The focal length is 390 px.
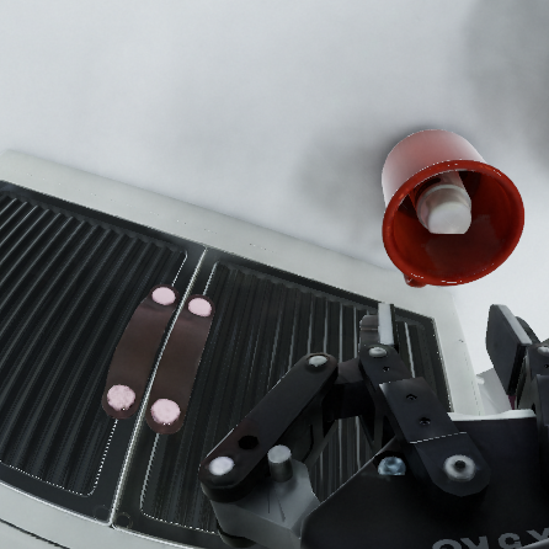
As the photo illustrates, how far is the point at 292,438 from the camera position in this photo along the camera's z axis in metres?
0.090

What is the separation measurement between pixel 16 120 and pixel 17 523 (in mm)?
320

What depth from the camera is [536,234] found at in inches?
11.58

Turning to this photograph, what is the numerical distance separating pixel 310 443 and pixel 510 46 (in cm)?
27.6

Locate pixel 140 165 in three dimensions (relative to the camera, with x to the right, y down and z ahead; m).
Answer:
(-0.113, -0.090, 0.309)

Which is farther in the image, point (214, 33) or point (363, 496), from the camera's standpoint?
point (214, 33)

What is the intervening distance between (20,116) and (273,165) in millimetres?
240

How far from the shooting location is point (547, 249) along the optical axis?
30.1cm

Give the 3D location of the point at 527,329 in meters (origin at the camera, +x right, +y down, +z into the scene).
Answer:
(0.096, 0.021, 0.127)

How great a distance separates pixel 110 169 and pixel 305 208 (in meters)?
0.173

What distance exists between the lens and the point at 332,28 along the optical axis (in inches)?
8.81

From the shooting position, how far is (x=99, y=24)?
0.234 meters

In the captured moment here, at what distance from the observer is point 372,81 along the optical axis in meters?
0.243

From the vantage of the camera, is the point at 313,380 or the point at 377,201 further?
the point at 377,201

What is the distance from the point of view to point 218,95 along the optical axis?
26.5cm

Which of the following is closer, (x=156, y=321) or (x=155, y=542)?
(x=155, y=542)

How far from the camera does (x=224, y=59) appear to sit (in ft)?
0.811
